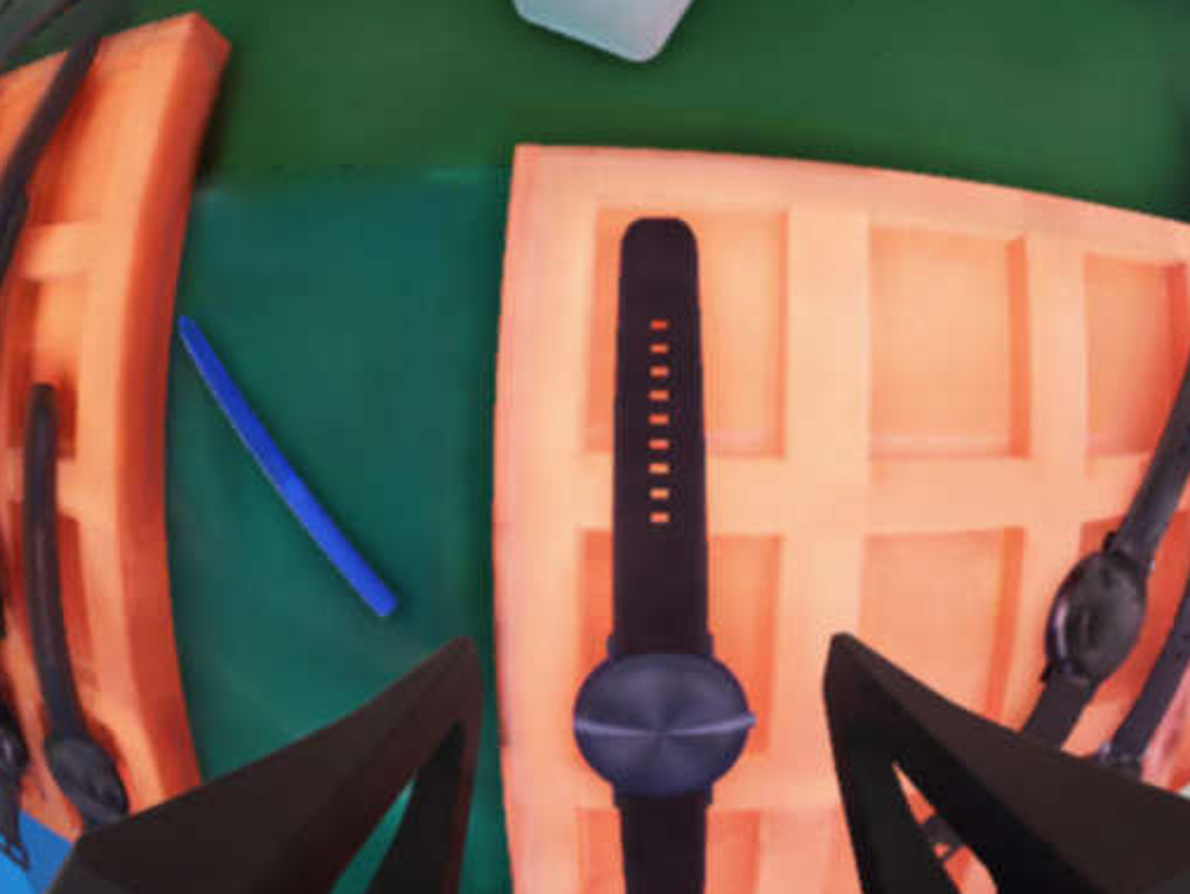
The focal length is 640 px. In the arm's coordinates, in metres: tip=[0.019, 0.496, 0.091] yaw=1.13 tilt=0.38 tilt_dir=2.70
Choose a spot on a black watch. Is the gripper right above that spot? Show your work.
Black watch: pixel (664, 775)
Where the gripper would land: (650, 594)
Error right in the image ≈ 0.003 m
Error up in the image ≈ -0.049 m
Image right, in the arm's axes = (cos(yaw), sin(yaw)) = (cos(1.13), sin(1.13)) = (0.427, 0.904)
Image up, in the arm's axes = (-sin(yaw), cos(yaw)) = (-0.904, 0.427)
Move = error right * image right + error up * image up = 0.003 * (0.427, 0.904) + (-0.049) * (-0.904, 0.427) = (0.046, -0.018) m
Goal = tip + move = (0.019, 0.496) + (0.046, -0.018) = (0.065, 0.478) m
Distance to move = sqrt(0.046^2 + (-0.018)^2) = 0.049 m
Lined up (within 0.02 m)? 0.049 >= 0.02, so no
